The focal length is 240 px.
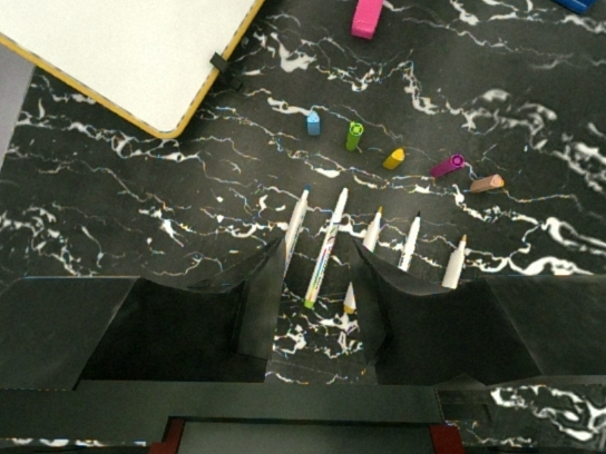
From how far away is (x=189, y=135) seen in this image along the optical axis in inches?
10.62

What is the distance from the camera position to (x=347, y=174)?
254mm

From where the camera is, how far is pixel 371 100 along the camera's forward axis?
0.254m

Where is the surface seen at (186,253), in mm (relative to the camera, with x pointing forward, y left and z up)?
(267, 126, -28)

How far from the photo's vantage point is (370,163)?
0.829ft

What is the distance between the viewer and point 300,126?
0.852 ft

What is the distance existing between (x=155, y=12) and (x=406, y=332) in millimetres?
307

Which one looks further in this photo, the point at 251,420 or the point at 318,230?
the point at 318,230

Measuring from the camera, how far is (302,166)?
259 mm

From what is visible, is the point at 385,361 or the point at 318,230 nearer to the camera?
the point at 385,361

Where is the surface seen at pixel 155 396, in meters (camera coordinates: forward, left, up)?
(0.026, 0.016, -0.018)

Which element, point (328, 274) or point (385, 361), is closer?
point (385, 361)

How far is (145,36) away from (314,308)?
0.987 ft

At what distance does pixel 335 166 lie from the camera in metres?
0.256

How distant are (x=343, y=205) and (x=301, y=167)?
6.2 centimetres

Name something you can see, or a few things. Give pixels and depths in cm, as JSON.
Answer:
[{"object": "magenta pen cap", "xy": [456, 159], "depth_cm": 20.6}, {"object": "white pen", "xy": [450, 278], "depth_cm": 23.4}]

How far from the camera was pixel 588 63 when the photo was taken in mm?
236

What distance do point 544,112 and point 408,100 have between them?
0.141 m
